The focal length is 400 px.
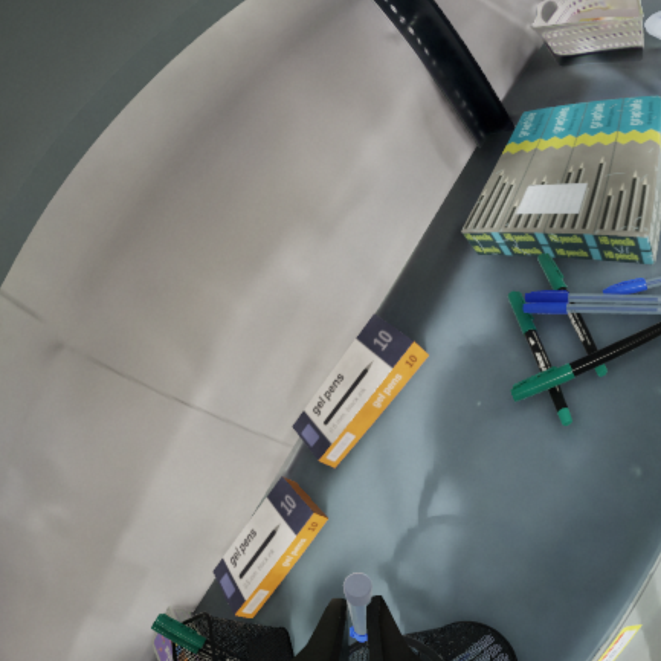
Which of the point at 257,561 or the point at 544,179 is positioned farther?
the point at 257,561

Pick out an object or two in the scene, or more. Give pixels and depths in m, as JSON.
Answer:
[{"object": "black mesh pen holder", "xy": [281, 638], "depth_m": 0.308}, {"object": "green-capped black pen", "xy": [591, 364], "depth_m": 0.246}, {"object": "blue pen", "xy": [353, 590], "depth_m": 0.085}, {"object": "orange white pen box", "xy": [380, 377], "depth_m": 0.388}, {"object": "pencil box pack", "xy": [585, 185], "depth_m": 0.308}, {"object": "white basket", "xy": [606, 37], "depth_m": 0.382}]

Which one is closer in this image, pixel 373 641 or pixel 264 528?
pixel 373 641

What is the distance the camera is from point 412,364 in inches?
15.41

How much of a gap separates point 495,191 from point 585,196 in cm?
11.1

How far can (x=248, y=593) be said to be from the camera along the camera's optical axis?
1.167ft

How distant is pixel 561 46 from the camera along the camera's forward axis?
45.9 cm

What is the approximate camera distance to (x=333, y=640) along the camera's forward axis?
7.7cm

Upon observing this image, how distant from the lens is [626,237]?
25.6cm

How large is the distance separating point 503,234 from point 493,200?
0.053 m

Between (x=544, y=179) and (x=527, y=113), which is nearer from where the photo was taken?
(x=544, y=179)

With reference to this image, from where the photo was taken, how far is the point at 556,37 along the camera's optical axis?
44.8 cm

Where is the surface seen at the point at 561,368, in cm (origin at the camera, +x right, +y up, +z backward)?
(16.9, -2.7, -26.0)

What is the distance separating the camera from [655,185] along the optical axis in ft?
0.823

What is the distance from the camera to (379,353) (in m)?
0.408

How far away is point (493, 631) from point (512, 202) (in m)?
0.386

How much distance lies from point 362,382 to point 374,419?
0.040 metres

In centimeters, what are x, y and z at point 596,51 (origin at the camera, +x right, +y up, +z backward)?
(39.9, 44.8, -42.0)
